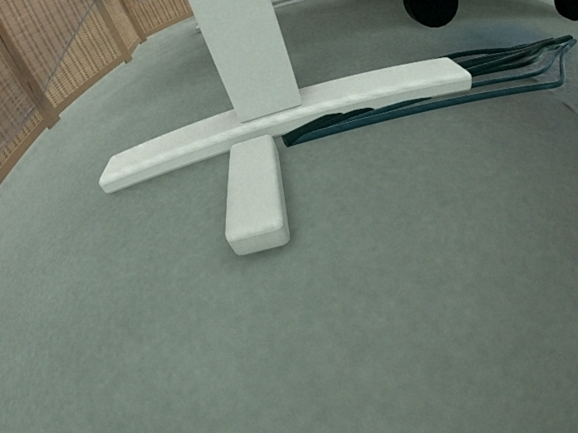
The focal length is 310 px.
Checking: how far is the off-white block at pixel (247, 190) from my camera right now, in centimetres? Return JSON.
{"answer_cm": 28.0}

If I drew a straight line from the spot at pixel (413, 82) to the spot at pixel (24, 99), how long would it be, in centimetres? Return JSON.
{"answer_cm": 119.2}

Depth reading at the spot at pixel (66, 1), in centimetres? Return JSON.
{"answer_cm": 82.8}

Pick the farther one: the spot at pixel (40, 11) or the spot at pixel (197, 142). Return JSON.
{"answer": "spot at pixel (40, 11)"}

What's the z-distance of the spot at pixel (138, 12) from the camera, in centimetres? Return JSON.
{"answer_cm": 144.3}

